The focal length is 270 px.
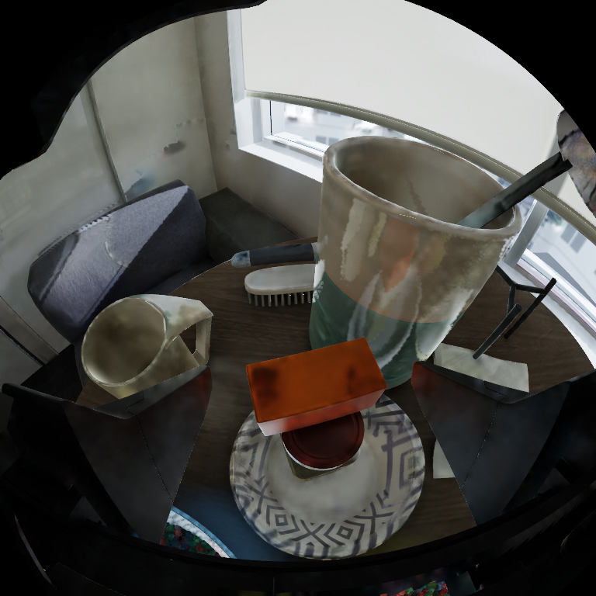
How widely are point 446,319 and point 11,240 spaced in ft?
5.506

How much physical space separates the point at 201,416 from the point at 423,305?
0.123m

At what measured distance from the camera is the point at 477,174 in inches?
6.16

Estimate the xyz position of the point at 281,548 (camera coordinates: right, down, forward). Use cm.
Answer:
(-1.2, 17.4, 13.2)

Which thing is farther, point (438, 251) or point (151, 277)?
point (151, 277)

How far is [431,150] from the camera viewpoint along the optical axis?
0.574 feet

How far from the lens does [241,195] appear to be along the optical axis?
1405mm

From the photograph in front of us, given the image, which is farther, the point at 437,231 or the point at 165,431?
the point at 437,231

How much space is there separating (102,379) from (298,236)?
1066 millimetres

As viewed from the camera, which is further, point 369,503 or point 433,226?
point 369,503

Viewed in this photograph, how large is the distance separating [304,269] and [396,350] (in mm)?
166

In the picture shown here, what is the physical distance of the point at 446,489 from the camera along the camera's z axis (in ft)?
0.596

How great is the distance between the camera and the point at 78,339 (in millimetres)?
1026

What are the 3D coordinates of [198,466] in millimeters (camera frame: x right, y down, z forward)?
(-90, 152, 200)

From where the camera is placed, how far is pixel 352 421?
13.0 cm

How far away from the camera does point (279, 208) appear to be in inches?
47.41

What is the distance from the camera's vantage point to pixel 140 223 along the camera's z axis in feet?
3.408
